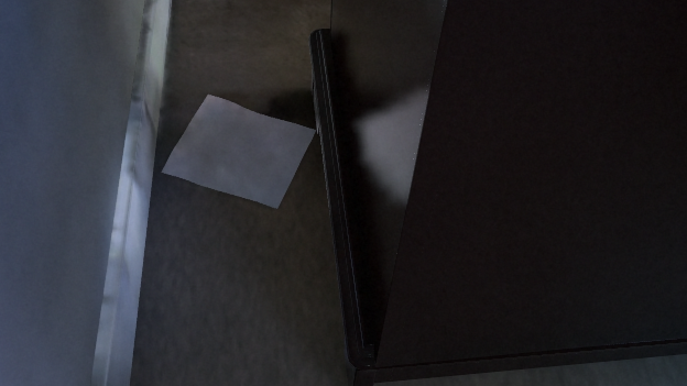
The depth of the tissue located at (243, 140) is 1.013 m.
The depth of the surface at (591, 209) is 0.526 m.
The depth of the surface at (625, 269) is 0.608 m.
